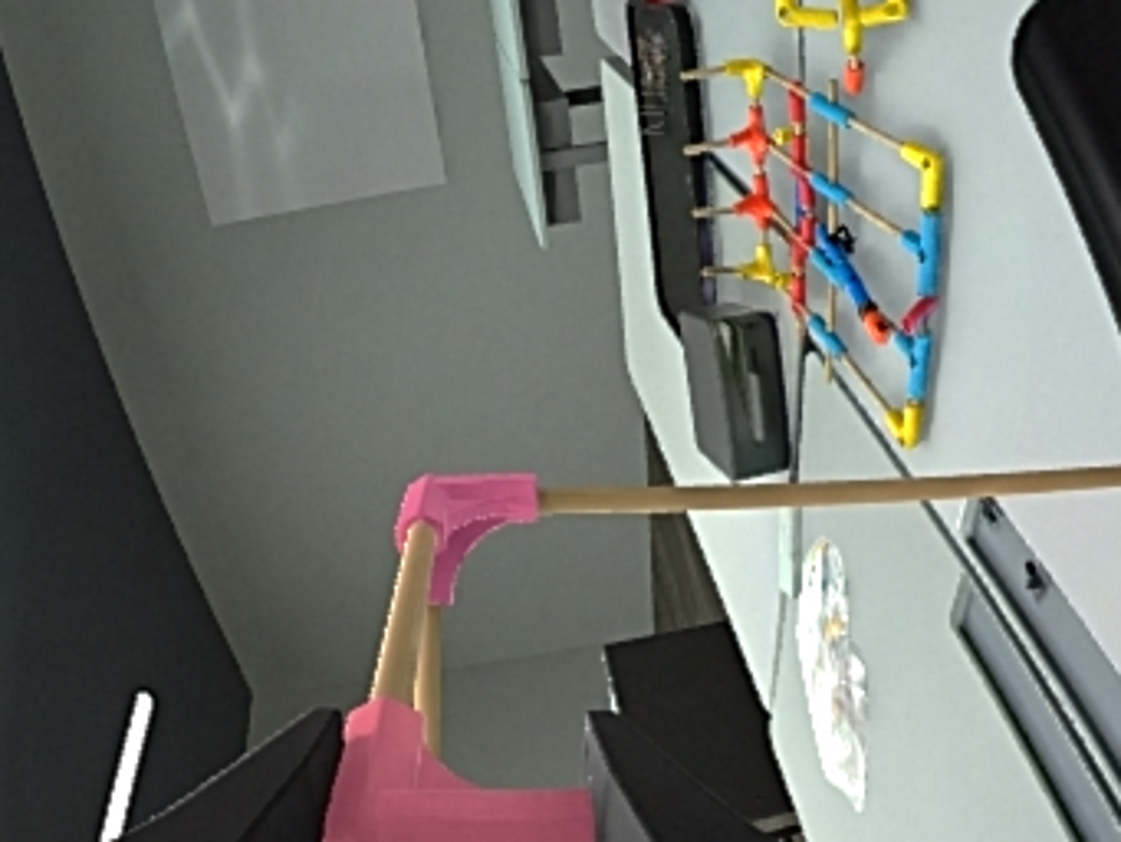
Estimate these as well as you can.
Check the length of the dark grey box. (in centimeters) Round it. 14 centimeters
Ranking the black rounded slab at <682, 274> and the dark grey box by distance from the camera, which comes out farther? the black rounded slab
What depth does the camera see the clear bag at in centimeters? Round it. 61 centimeters
